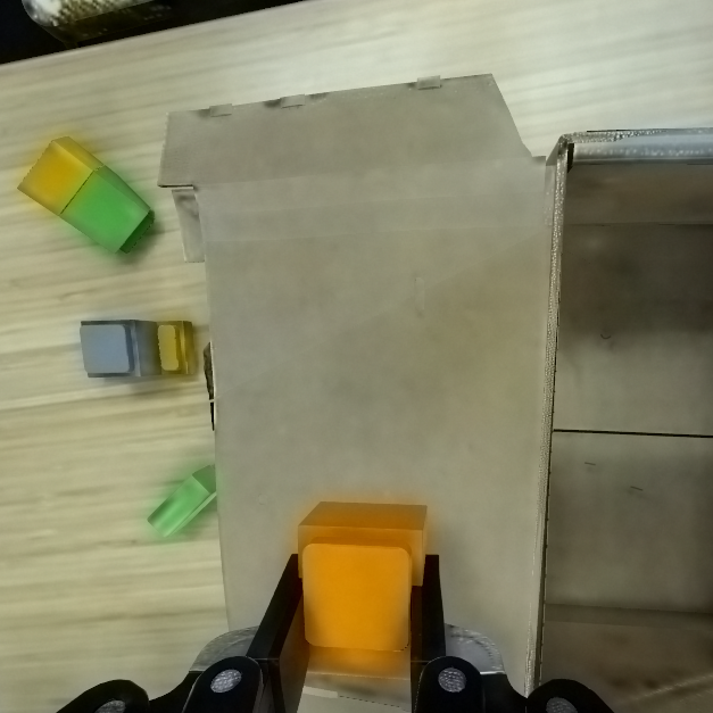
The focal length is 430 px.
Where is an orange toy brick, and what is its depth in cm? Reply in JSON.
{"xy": [349, 572], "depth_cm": 10.4}
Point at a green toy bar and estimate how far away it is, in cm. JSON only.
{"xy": [199, 489], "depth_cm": 25.8}
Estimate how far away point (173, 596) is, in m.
0.295
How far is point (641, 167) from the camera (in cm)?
14.2
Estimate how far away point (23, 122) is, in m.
0.256
